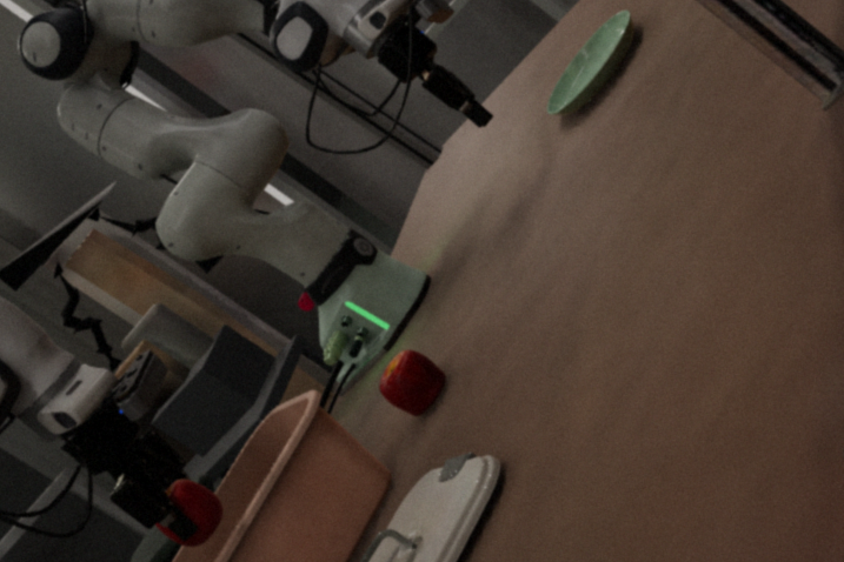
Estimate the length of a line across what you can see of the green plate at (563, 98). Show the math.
Physical span ≈ 18.0 cm
Edges: (557, 113), (630, 16)
Span in the image = √((630 − 557)² + (113 − 16)²) = 121 px
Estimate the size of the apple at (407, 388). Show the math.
Physical span ≈ 7.3 cm
Edges: (396, 406), (428, 358)
Span in the image = √((428 − 396)² + (406 − 358)²) = 58 px
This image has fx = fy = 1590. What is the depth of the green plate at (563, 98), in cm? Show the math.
Distance = focal length × physical span / span in the image = 1590 × 18.0 / 121 = 236.5 cm
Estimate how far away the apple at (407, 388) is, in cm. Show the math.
Distance = focal length × physical span / span in the image = 1590 × 7.3 / 58 = 200.1 cm
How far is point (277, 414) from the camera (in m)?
2.06
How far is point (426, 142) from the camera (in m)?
3.07
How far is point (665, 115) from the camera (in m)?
1.99
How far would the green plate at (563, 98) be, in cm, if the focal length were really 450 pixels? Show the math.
Distance = focal length × physical span / span in the image = 450 × 18.0 / 121 = 66.9 cm
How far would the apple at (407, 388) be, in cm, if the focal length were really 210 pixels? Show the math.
Distance = focal length × physical span / span in the image = 210 × 7.3 / 58 = 26.4 cm
